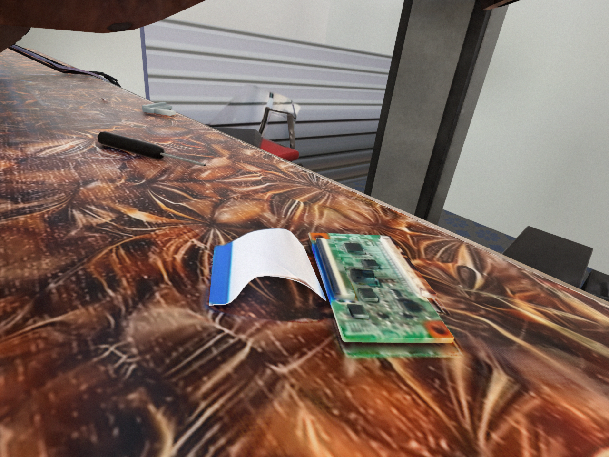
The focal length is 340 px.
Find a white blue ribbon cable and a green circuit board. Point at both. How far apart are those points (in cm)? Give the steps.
White blue ribbon cable: at (289, 254), depth ≈ 11.0 cm
Green circuit board: at (352, 269), depth ≈ 11.4 cm
Offset across the image ≈ 2.1 cm
Depth offset = 11.4 - 11.0 = 0.4 cm
Distance = √(offset across the image² + depth offset²) = √(2.1² + 0.4²) = 2.1 cm
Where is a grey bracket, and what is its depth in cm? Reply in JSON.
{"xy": [155, 109], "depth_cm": 33.0}
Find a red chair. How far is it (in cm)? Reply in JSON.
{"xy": [279, 149], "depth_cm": 149.0}
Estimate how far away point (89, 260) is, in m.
0.111
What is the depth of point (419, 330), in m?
0.095
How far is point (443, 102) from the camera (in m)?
0.583
